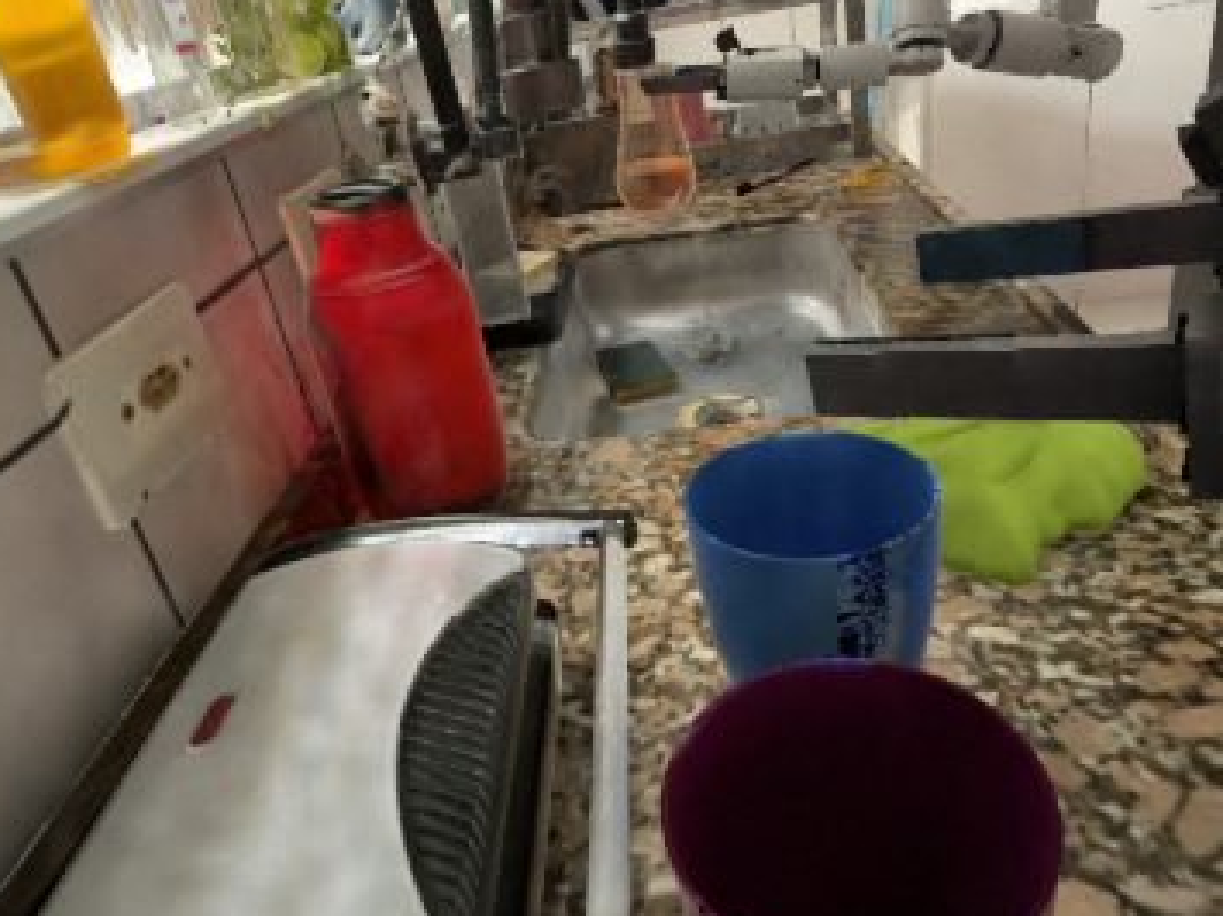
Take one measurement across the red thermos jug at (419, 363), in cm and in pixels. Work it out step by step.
Real size ≈ 9.9 cm
Endpoints: (324, 387), (485, 348)
Apparent size = √((485 − 324)² + (387 − 348)²) = 166 px
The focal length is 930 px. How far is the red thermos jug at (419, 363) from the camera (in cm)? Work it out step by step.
Depth = focal length × real size ÷ apparent size = 930 × 9.9 ÷ 166 = 55.5 cm
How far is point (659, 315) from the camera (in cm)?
121.8
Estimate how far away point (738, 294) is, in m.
1.21
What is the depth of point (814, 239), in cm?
115.8
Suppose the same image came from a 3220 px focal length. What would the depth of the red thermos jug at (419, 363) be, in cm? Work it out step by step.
Depth = focal length × real size ÷ apparent size = 3220 × 9.9 ÷ 166 = 192.0 cm
